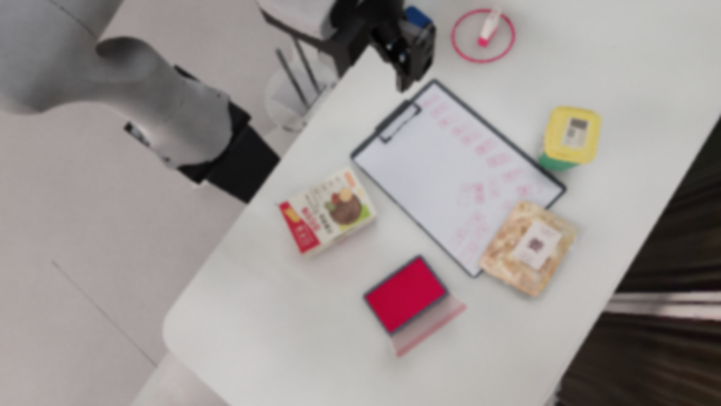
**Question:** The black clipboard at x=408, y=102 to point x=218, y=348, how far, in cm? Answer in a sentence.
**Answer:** In the real scene, the black clipboard at x=408, y=102 and point x=218, y=348 are separated by 56.4 centimeters, point to point.

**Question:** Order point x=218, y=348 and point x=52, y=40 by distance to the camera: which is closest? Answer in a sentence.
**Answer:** Comparing how far point x=218, y=348 and point x=52, y=40 are from the camera, the nearer is point x=52, y=40.

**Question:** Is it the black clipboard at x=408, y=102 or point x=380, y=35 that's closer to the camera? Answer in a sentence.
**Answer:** Comparing the black clipboard at x=408, y=102 and point x=380, y=35, the smaller distance from the camera belongs to point x=380, y=35.

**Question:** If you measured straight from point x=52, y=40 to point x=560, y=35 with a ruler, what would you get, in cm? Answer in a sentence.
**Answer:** The 3D distance between point x=52, y=40 and point x=560, y=35 comes to 78.6 centimeters.

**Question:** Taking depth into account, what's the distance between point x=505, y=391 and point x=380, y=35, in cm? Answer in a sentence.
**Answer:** The 3D distance between point x=505, y=391 and point x=380, y=35 comes to 54.8 centimeters.

